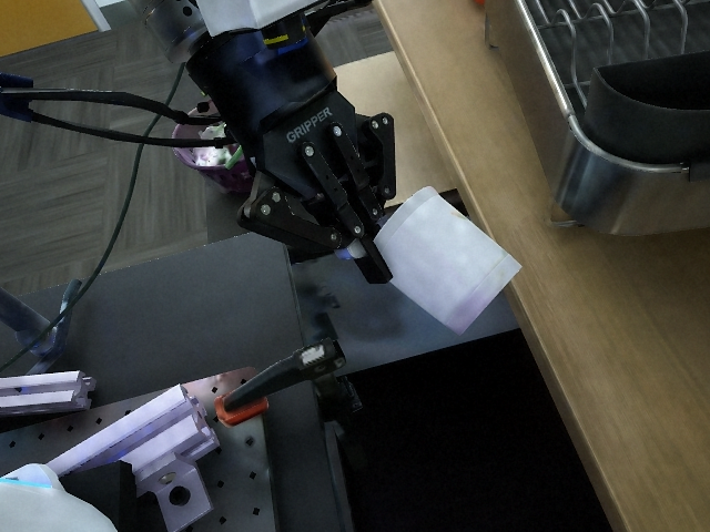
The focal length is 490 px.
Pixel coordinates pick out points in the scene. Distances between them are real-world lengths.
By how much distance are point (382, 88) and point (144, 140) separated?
2.118ft

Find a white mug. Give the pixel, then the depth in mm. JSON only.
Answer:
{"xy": [470, 278], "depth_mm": 306}

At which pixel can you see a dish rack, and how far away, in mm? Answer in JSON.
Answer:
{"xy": [592, 173], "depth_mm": 308}

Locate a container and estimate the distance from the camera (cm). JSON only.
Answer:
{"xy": [233, 166], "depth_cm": 69.5}

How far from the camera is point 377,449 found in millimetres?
1079

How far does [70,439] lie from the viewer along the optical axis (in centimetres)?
41.2

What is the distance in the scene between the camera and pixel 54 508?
0.964 feet

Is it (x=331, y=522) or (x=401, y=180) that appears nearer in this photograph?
(x=331, y=522)

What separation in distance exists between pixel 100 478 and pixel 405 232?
26.0cm

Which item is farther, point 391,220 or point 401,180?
point 401,180

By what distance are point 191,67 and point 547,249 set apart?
299 mm

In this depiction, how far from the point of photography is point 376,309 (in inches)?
36.28

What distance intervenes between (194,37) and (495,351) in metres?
1.042

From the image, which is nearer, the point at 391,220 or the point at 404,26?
the point at 391,220

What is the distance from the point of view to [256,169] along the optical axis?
28.2 cm

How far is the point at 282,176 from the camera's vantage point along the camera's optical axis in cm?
28.6

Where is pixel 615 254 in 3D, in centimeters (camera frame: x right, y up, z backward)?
(20.8, 0.9, -39.5)

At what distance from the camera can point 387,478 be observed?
3.427 ft

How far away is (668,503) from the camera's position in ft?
0.982

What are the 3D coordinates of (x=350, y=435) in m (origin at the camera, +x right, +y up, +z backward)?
(-0.005, -0.174, -0.506)
